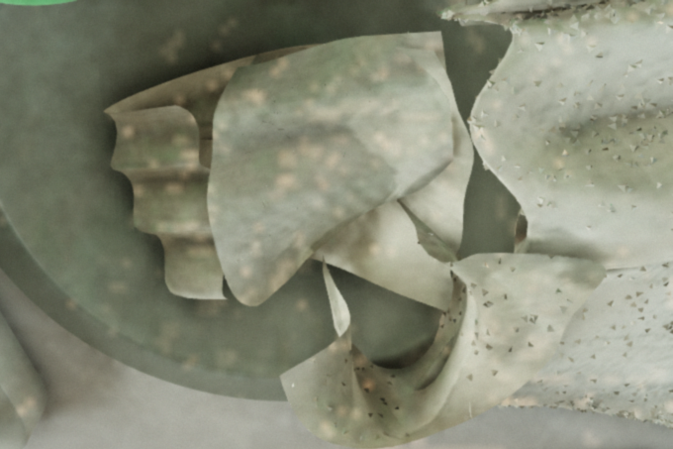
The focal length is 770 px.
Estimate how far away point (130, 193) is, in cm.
25.1
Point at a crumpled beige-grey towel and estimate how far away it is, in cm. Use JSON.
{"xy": [595, 139], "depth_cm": 16.7}
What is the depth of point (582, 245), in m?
0.169
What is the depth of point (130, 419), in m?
0.257
